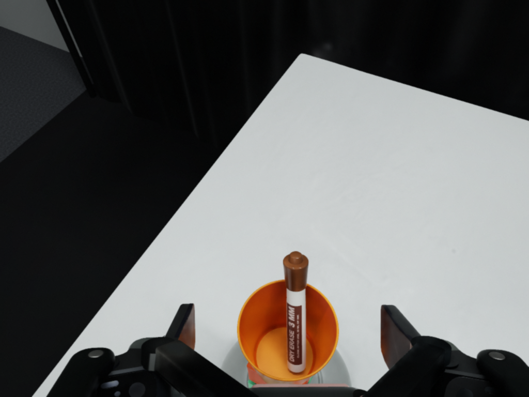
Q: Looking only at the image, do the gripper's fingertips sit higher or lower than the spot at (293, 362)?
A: higher
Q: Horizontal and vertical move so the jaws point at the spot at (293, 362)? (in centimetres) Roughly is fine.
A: right 1 cm, down 11 cm
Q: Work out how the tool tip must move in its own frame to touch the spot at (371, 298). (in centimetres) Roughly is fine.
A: right 14 cm, down 15 cm, forward 38 cm
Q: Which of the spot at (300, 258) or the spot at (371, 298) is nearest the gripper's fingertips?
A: the spot at (300, 258)
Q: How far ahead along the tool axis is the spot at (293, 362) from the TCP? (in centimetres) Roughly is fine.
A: 14 cm
